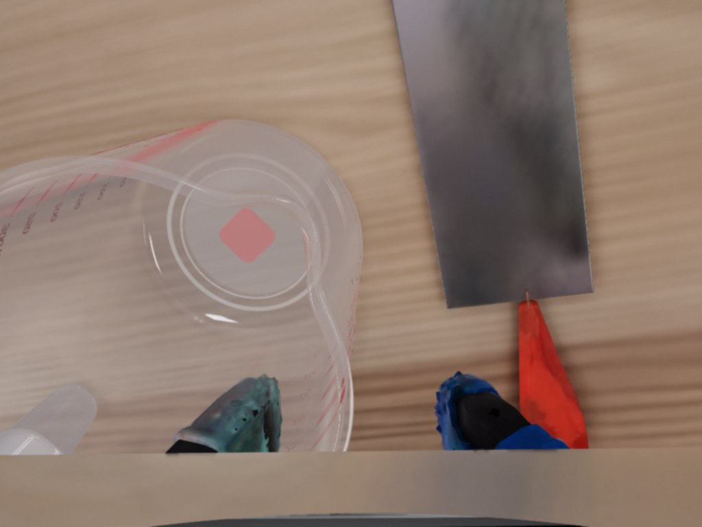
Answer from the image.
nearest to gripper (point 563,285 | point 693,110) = point 563,285
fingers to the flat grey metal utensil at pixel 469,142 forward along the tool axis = 79mm
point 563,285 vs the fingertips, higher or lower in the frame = higher
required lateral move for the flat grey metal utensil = right
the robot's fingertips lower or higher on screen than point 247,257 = lower
